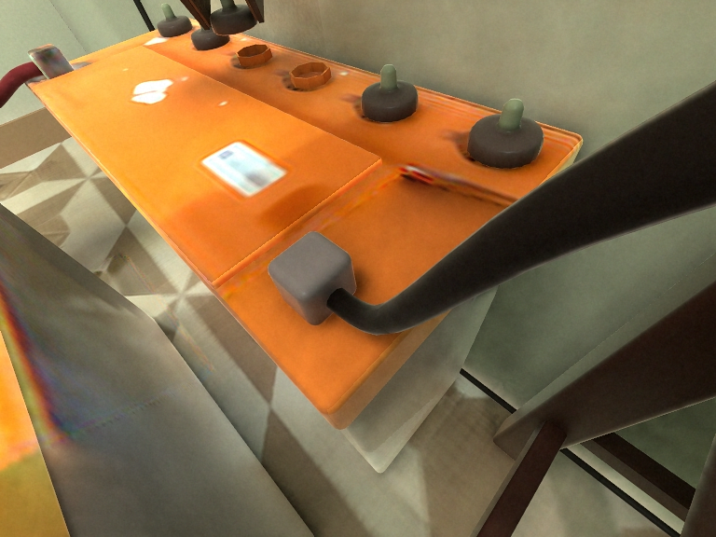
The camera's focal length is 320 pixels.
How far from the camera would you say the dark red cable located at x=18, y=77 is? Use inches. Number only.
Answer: 11.7
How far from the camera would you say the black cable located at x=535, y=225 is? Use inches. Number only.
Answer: 1.4
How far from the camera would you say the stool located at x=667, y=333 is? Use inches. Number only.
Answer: 5.8
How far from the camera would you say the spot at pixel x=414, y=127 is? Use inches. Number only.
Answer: 7.3
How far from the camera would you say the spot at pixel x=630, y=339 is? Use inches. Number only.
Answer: 6.7
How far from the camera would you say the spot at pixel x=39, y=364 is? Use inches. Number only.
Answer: 7.4
